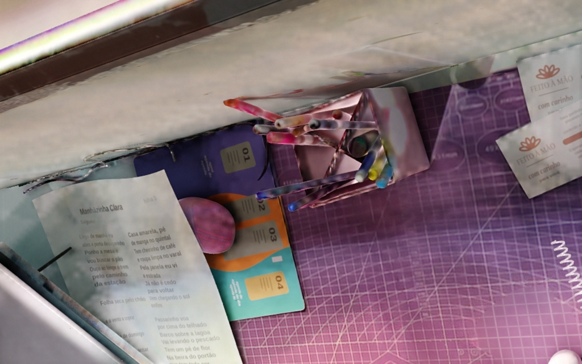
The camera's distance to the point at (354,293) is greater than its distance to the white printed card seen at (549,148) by 107 mm.
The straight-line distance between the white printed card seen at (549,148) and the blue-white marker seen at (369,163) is 171 mm.
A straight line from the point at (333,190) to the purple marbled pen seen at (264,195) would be 71 mm long.
